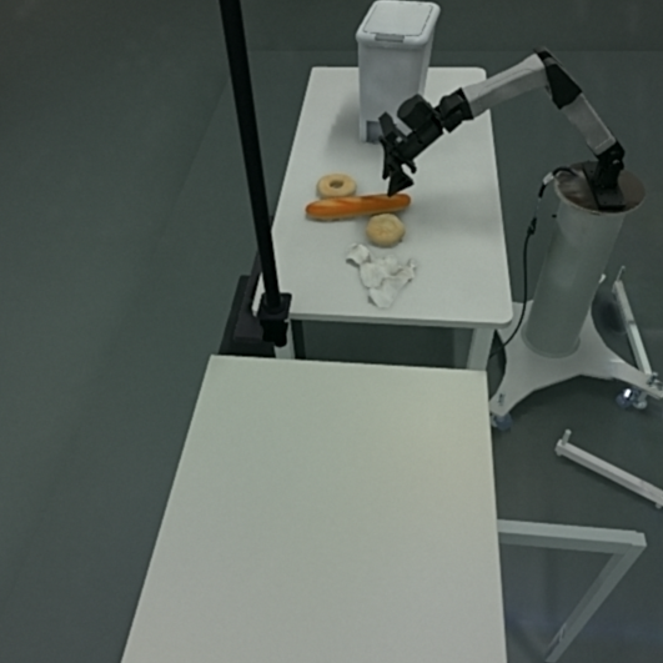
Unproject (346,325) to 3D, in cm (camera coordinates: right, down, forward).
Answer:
(5.7, -2.5, 249.0)

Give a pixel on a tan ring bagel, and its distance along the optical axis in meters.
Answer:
(348, 184), 1.785 meters

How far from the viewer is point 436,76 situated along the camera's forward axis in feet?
7.293

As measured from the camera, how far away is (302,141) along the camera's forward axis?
1.988m

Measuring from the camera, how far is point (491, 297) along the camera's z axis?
1.516 m

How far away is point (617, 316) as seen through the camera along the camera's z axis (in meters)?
2.471

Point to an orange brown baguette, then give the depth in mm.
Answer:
(385, 202), 1718 mm

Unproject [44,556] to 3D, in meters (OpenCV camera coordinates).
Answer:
(-0.859, 0.672, 1.914)

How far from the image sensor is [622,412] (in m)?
2.184

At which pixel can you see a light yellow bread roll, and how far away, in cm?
(382, 232), 163.2 cm

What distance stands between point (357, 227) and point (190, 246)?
1329 mm

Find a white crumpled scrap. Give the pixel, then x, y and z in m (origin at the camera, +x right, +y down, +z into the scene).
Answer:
(383, 281), at (0.125, -0.119, 1.542)

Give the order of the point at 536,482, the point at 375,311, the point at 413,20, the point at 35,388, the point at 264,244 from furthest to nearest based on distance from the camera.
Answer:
the point at 35,388 → the point at 536,482 → the point at 413,20 → the point at 375,311 → the point at 264,244

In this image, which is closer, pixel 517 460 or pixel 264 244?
pixel 264 244

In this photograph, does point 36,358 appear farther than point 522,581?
Yes

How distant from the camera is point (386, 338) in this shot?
243.7cm

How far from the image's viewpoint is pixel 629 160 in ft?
10.279

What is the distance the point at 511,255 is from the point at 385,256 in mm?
1275

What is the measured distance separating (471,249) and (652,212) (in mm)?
1654

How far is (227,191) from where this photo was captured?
3093 mm

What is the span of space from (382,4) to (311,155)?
1.506 ft
